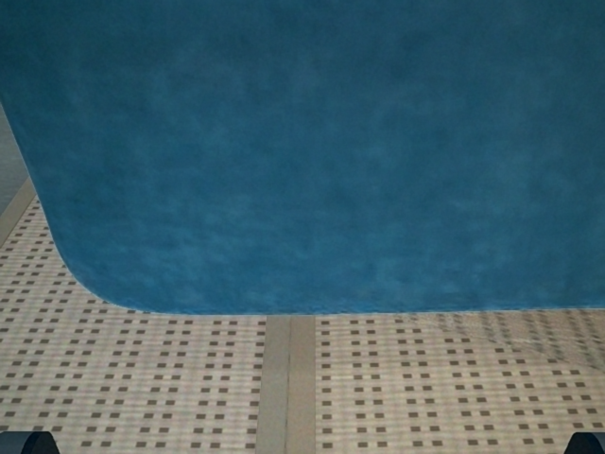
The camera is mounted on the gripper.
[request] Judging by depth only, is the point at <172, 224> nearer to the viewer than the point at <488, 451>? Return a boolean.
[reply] true
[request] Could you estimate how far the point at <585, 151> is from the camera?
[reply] I'd estimate 34 centimetres.
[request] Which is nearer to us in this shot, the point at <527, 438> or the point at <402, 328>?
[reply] The point at <527, 438> is nearer.
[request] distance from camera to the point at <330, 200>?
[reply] Around 37 centimetres.
